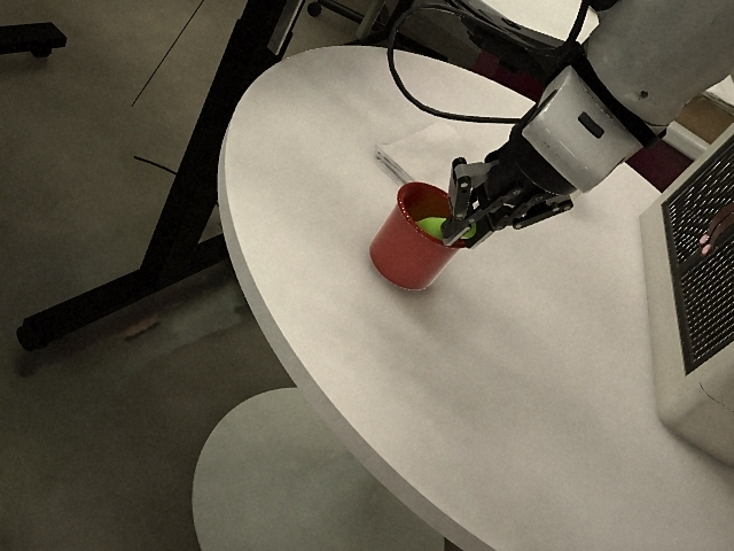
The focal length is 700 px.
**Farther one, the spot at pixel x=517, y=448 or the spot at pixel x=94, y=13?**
The spot at pixel x=94, y=13.

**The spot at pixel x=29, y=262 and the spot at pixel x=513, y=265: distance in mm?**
1052 millimeters.

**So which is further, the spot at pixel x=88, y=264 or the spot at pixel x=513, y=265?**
The spot at pixel x=88, y=264.

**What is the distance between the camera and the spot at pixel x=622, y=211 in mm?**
1125 millimeters.

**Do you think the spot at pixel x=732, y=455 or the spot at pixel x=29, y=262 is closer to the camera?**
The spot at pixel x=732, y=455.

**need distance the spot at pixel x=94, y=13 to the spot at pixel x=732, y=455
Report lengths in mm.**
2103 millimeters.

